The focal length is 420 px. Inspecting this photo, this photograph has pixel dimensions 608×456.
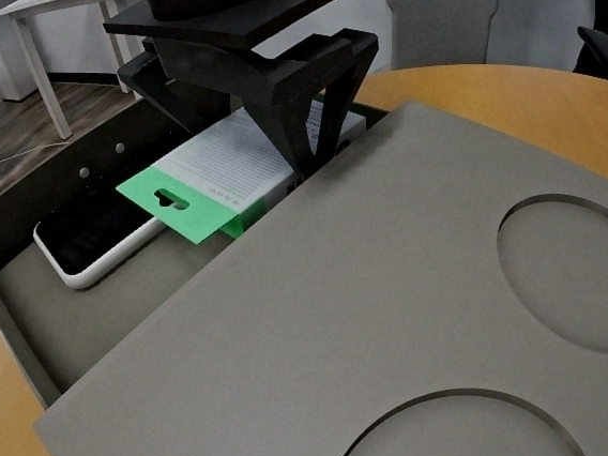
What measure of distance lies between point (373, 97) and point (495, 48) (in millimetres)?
1183

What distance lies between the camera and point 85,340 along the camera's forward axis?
187mm

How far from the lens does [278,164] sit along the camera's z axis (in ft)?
0.675

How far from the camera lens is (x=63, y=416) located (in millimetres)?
110

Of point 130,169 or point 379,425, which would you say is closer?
point 379,425

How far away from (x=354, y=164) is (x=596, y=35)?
0.865m

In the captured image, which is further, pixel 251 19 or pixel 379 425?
pixel 251 19

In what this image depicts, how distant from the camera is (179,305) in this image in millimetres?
140

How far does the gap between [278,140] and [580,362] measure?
0.454 ft

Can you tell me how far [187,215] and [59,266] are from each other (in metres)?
0.095

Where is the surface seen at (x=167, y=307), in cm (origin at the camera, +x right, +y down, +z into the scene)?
(-4.8, 2.8, 14.0)

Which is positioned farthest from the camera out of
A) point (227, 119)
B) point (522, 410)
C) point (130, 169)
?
point (130, 169)

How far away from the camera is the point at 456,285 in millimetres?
137

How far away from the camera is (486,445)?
10.1cm

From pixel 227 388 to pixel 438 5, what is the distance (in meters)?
0.652

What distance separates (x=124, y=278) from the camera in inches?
8.45

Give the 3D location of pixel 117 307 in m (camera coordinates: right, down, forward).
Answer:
(-0.097, 0.041, 0.200)

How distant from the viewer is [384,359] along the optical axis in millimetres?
120

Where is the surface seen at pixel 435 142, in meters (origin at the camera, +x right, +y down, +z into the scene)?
(0.064, -0.042, 0.197)

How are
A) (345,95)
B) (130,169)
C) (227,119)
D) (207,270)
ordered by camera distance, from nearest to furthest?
1. (207,270)
2. (345,95)
3. (227,119)
4. (130,169)

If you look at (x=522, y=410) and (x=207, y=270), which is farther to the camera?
(x=207, y=270)

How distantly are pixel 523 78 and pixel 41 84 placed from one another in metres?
2.014

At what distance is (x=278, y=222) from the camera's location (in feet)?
0.543
